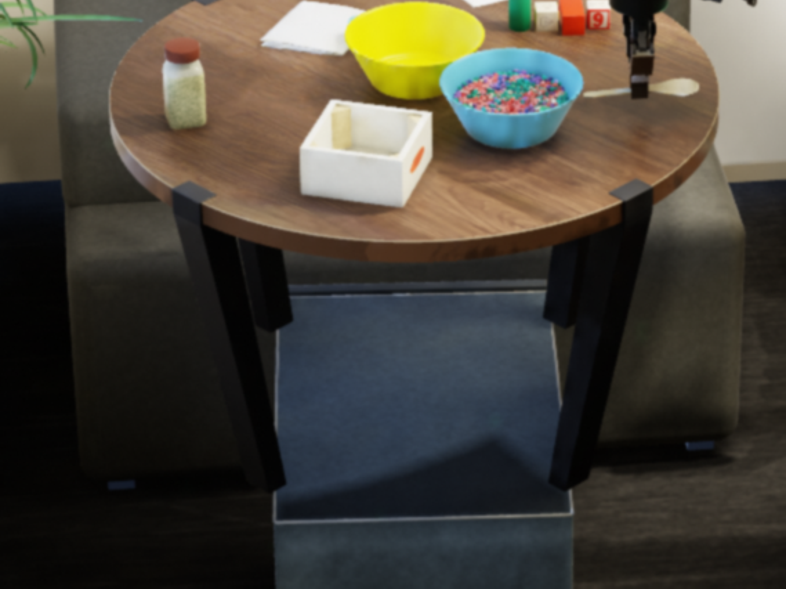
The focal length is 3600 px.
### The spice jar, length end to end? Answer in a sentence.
The length of the spice jar is about 0.4 ft.

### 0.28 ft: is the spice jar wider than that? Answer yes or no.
no

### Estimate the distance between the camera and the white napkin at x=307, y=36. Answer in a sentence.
The white napkin at x=307, y=36 sits 15.3 ft from the camera.

